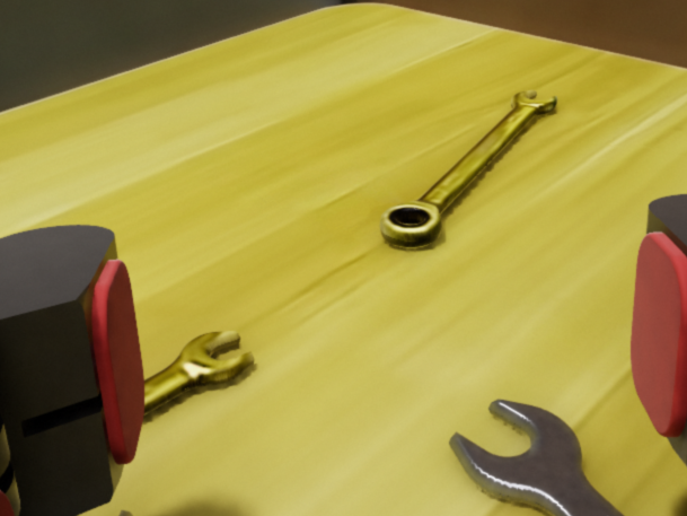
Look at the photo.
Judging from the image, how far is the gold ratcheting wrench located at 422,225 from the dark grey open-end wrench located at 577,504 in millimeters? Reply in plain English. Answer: 130 millimetres
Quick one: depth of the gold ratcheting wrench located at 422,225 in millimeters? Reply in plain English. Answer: Its depth is about 293 millimetres.
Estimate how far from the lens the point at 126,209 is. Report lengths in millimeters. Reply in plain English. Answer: Close to 334 millimetres.
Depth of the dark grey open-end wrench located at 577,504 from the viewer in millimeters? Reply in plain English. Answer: Somewhere near 187 millimetres.
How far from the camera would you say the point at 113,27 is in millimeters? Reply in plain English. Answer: About 479 millimetres from the camera.
